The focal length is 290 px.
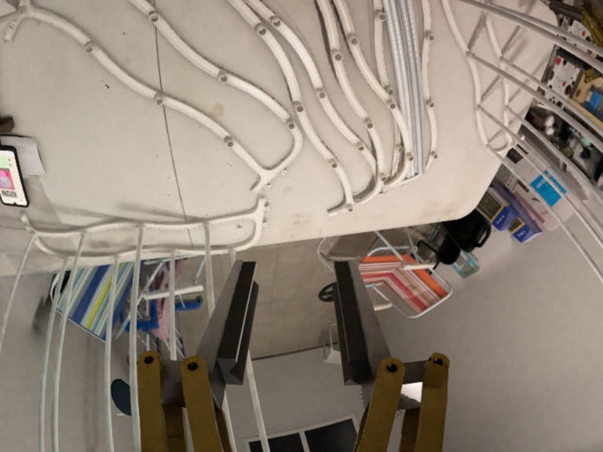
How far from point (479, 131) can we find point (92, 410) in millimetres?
2259

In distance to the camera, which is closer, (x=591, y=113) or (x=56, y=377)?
(x=56, y=377)

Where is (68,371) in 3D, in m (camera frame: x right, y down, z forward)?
(-1.274, 0.797, 1.114)

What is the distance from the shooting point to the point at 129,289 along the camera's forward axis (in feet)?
3.591

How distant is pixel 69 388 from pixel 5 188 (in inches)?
52.25

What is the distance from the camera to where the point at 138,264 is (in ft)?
1.693

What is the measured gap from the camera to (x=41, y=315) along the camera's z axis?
1.006m

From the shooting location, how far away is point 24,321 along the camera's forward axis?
2.831ft

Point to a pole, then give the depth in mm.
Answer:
(133, 337), 412 mm

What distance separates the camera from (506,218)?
4.818 feet

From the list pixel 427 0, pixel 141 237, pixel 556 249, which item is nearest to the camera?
pixel 427 0

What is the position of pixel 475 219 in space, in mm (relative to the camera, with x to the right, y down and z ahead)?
(1164, -45, 1734)

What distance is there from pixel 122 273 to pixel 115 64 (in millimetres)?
959

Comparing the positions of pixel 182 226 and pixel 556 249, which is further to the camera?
pixel 556 249

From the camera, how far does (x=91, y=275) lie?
0.900 m

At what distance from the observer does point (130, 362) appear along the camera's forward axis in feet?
1.248

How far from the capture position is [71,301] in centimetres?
80.0

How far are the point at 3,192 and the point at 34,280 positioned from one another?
974 mm
